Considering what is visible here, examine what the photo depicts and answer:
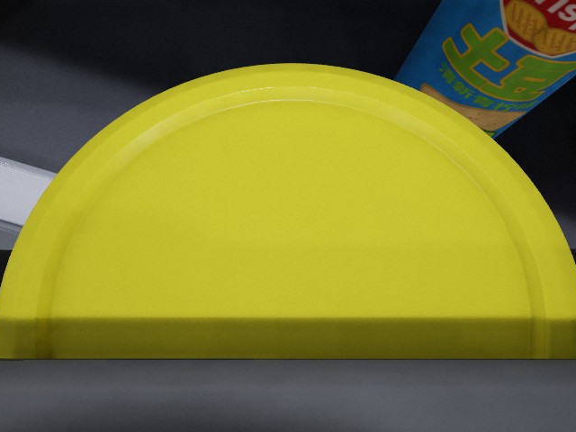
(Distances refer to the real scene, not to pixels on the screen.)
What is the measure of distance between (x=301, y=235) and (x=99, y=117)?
29.9 centimetres

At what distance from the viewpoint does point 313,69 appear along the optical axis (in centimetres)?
8.6

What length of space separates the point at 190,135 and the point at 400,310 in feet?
0.120

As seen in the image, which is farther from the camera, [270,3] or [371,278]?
[270,3]

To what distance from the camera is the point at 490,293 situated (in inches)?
2.82

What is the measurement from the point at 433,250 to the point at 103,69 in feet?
1.047

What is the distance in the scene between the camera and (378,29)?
37.4 centimetres

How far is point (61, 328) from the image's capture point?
2.78 inches

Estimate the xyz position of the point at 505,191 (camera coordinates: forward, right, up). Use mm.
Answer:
(76, 28, 3)

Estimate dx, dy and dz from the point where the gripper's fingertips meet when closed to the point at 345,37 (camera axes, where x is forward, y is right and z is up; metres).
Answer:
(0.279, 0.035, 0.122)

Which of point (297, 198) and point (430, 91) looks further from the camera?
point (430, 91)

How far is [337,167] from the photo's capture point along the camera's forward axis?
80 millimetres

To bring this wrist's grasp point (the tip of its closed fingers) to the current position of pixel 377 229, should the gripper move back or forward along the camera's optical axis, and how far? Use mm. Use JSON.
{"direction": "back", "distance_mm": 17}

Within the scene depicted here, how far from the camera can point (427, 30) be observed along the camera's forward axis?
0.936 ft

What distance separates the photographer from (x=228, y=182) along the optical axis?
79 millimetres

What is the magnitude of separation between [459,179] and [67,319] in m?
0.052

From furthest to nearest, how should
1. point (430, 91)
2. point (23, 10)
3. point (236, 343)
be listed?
1. point (23, 10)
2. point (430, 91)
3. point (236, 343)

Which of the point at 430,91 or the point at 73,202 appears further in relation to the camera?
the point at 430,91

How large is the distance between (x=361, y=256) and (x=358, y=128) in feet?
0.063

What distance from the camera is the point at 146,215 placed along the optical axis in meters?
0.077

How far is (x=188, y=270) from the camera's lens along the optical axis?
0.073m

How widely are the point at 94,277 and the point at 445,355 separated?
0.140 ft

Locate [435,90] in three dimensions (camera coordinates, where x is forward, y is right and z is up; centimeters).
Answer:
(28.6, 7.0, 6.0)

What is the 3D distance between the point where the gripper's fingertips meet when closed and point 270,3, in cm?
31.4

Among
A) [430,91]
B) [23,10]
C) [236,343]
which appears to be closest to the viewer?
[236,343]

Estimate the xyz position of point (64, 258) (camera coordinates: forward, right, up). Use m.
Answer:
(0.075, -0.028, -0.005)

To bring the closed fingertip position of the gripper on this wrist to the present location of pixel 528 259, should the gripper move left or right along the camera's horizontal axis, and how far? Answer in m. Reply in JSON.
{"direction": "right", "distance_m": 0.029}
